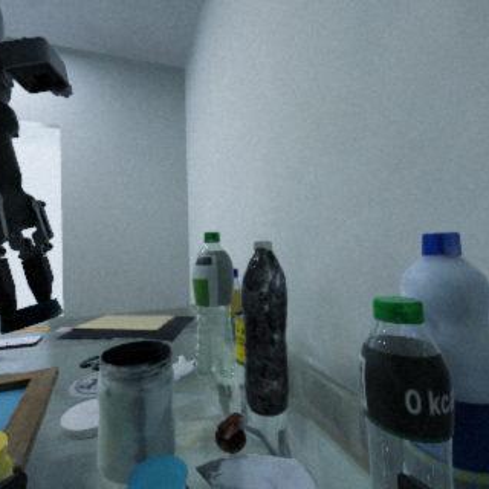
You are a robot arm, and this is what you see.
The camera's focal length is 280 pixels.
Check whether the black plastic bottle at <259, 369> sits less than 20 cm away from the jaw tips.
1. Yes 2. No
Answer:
2.
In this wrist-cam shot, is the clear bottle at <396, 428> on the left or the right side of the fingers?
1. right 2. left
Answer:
1.
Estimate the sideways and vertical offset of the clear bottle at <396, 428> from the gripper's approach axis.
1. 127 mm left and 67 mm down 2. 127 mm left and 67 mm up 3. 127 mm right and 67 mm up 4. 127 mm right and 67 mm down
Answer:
4.
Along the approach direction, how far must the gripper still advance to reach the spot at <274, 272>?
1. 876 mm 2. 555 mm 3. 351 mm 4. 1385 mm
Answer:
3.
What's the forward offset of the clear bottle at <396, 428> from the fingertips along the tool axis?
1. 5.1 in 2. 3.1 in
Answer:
1.
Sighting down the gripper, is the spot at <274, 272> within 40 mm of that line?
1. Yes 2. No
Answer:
2.
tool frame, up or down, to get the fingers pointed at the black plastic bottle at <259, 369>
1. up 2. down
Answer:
2.
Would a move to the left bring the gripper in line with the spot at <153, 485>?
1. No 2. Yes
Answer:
2.
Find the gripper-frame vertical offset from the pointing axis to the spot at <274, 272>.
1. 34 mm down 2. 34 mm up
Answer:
2.
